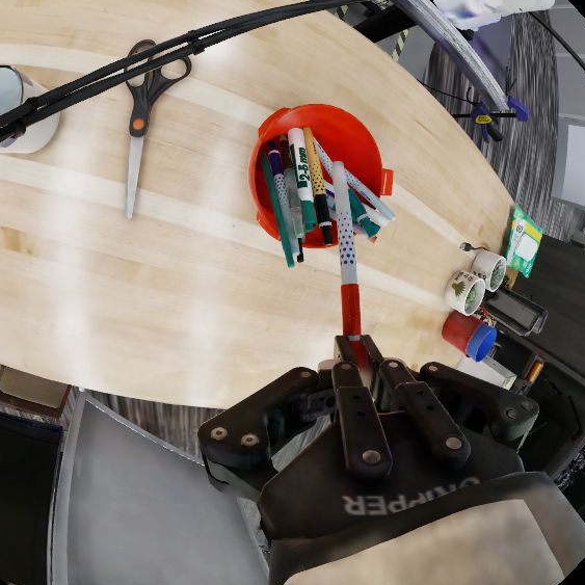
Question: Which is at a greater distance from the camera, the spot at pixel (x=74, y=256) or the white pot at (x=496, y=269)?
Answer: The white pot at (x=496, y=269).

Question: Which is at a greater distance from the camera, the writing utensil at (x=294, y=197) or the spot at pixel (x=166, y=346)?
Answer: The spot at pixel (x=166, y=346).

Question: Which is at a greater distance from the camera, the scissors at (x=136, y=126) or the marker at (x=349, y=268)?
Answer: The scissors.

Question: Which is at a greater distance from the camera, the spot at pixel (x=362, y=422) or the spot at pixel (x=301, y=73)?
Answer: The spot at pixel (x=301, y=73).

